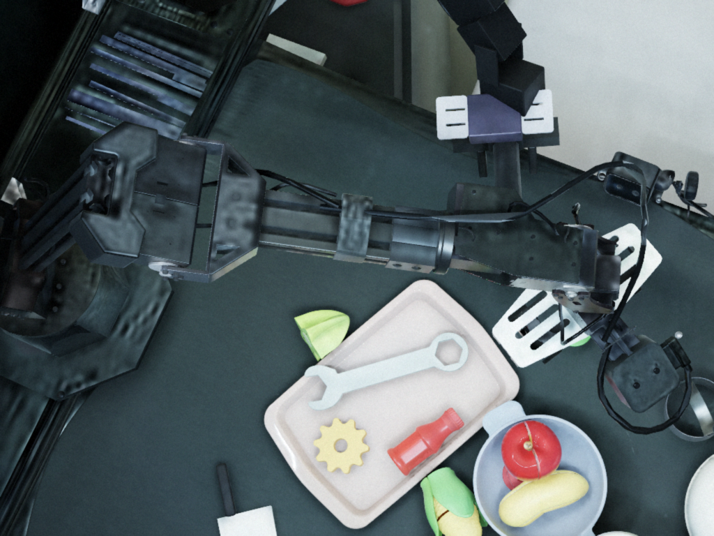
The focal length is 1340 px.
Operator: how far away is the light gray wrench at (383,373) from the camera in this shot
1) 190 centimetres
2) 129 centimetres
3) 281 centimetres
Robot: 2
Operator: Tell me how far it is between the red toy at (426,434) and the white cleaver at (260,518).
1) 18 centimetres
2) 28 centimetres
Robot: 1
Operator: Tell me how far into the scene the toy vegetable at (448,495) sits, measured from the camera.
1) 35 centimetres
2) 122 centimetres
3) 228 centimetres
4) 65 centimetres
Robot: 2
Operator: depth of the small dark gray cup at (708,429)
1) 242 centimetres
2) 120 centimetres
3) 59 centimetres
4) 490 centimetres
Robot: 2
